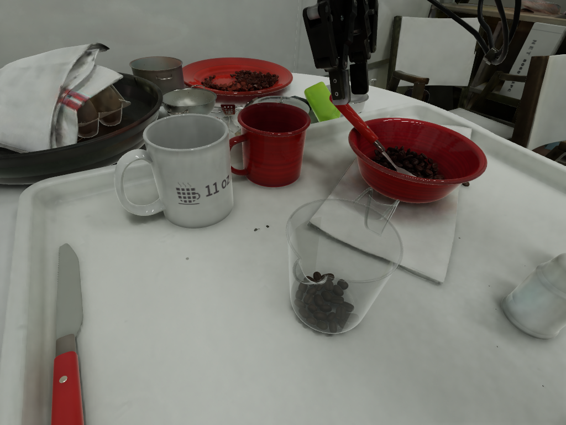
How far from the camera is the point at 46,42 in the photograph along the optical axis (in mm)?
641

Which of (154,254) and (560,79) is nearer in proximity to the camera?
(154,254)

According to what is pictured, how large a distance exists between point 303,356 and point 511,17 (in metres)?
1.848

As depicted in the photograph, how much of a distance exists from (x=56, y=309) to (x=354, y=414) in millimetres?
248

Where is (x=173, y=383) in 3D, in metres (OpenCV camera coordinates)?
(-0.077, 0.120, 0.214)

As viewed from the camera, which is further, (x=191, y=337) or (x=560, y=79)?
(x=560, y=79)

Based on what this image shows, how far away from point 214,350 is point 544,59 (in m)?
1.228

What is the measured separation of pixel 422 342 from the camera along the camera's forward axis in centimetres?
24.7

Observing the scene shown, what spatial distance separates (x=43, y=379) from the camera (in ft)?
0.678

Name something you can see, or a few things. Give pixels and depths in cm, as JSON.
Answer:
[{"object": "white mug", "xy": [181, 154], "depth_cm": 27.2}, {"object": "clear measuring cup", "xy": [355, 257], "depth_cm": 26.7}, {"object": "red-handled spoon", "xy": [345, 112], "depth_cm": 39.6}, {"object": "red handled knife", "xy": [69, 284], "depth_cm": 26.6}, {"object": "red cup", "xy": [263, 160], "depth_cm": 37.0}]

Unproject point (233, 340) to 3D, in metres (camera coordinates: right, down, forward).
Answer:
(-0.039, 0.101, 0.240)

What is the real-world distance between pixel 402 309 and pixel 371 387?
76 mm

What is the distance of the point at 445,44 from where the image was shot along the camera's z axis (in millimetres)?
1506

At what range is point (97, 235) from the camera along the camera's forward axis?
1.042 feet

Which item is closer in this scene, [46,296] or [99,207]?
[46,296]

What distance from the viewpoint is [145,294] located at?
0.267 meters

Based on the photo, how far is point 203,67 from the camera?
73.9cm

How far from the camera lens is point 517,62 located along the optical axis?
55.75 inches
